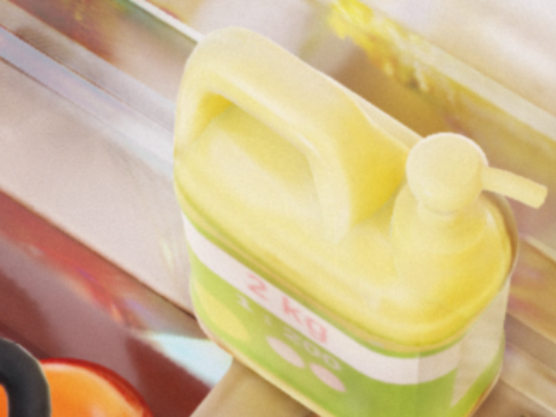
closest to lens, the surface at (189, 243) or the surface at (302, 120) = surface at (302, 120)
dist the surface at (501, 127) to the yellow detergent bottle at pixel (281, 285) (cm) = 12.8
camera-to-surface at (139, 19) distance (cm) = 94.0
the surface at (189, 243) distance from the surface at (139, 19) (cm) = 13.7
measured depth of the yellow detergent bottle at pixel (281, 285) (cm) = 80.8
